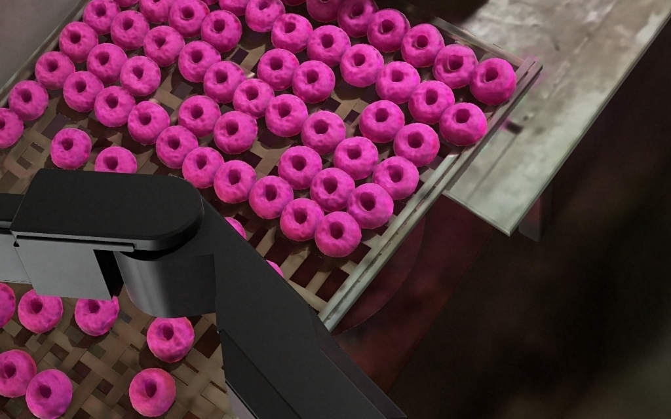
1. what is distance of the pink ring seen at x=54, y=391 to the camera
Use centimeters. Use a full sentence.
The pink ring seen at x=54, y=391 appears at a camera distance of 109.3 centimetres.
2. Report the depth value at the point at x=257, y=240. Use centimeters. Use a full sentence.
The depth at the point at x=257, y=240 is 154.6 centimetres.
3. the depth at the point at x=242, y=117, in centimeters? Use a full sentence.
From the look of it, the point at x=242, y=117 is 118.4 centimetres from the camera.
